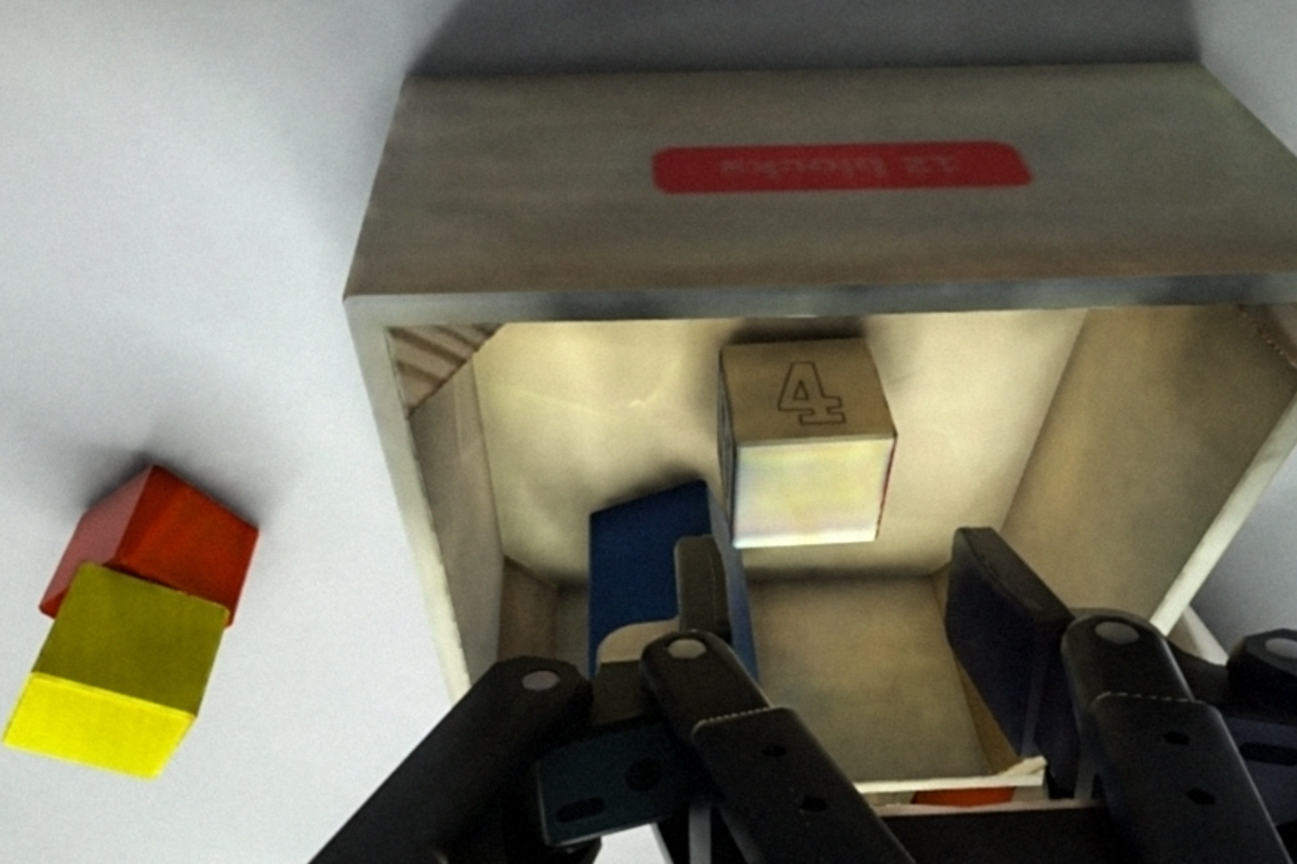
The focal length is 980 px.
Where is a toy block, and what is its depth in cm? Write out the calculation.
Pixel: (781, 397)
Opposite edges: (802, 341), (813, 543)
Apparent size = √((813 - 802)² + (543 - 341)²) = 202 px
Physical size ≈ 4.0 cm
Depth = focal length × physical size / apparent size = 980 × 4.0 / 202 = 19.4 cm
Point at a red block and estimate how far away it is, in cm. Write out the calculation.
Pixel: (196, 544)
Opposite edges: (75, 527), (238, 605)
Apparent size = √((238 - 75)² + (605 - 527)²) = 181 px
Physical size ≈ 4.2 cm
Depth = focal length × physical size / apparent size = 980 × 4.2 / 181 = 22.7 cm
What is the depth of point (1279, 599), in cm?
27.3
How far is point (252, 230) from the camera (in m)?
0.178
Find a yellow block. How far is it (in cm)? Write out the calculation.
Pixel: (119, 686)
Opposite edges: (87, 764), (146, 581)
Apparent size = √((146 - 87)² + (764 - 581)²) = 192 px
Physical size ≈ 4.0 cm
Depth = focal length × physical size / apparent size = 980 × 4.0 / 192 = 20.4 cm
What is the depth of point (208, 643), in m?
0.203
